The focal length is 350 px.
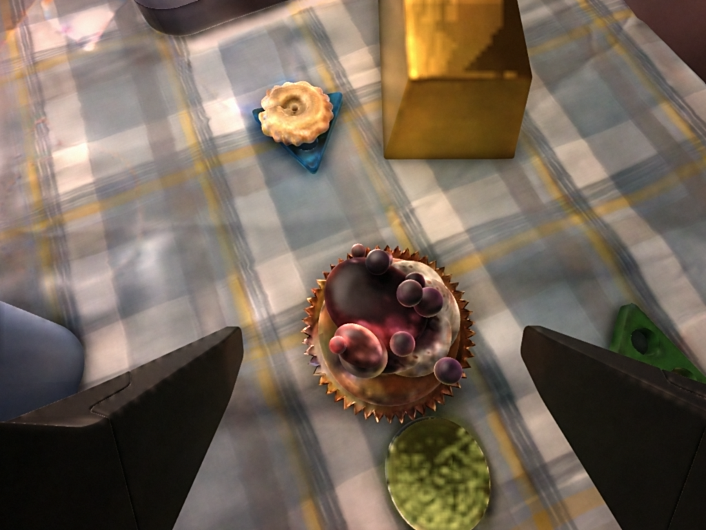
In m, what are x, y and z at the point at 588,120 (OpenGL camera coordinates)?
(0.138, 0.084, -0.203)

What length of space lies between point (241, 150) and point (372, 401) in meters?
0.15

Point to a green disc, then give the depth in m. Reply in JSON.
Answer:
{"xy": [422, 486], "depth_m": 0.145}

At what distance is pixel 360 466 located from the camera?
0.15m

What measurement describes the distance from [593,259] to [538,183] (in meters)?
0.05

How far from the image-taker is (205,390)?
0.274ft

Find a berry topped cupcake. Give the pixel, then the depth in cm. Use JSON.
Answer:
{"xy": [359, 313], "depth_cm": 11.1}

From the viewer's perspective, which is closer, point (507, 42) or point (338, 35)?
point (507, 42)

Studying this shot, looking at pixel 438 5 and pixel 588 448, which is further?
pixel 438 5

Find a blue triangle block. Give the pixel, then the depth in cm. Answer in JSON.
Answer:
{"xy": [315, 158], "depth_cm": 19.1}

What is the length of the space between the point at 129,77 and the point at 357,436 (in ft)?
0.81

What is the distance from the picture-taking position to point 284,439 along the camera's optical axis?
0.15 m

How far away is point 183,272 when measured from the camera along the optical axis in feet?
0.58

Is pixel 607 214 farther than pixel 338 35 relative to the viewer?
No

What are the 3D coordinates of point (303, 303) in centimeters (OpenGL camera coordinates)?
(-2.4, -1.9, -17.3)

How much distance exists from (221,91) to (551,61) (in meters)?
0.20

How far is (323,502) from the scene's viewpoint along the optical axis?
0.15 metres

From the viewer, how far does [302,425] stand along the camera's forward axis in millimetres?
156

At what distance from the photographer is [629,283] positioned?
0.17 m

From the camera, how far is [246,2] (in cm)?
22.1

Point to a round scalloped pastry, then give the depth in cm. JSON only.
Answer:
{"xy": [303, 117], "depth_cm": 18.6}
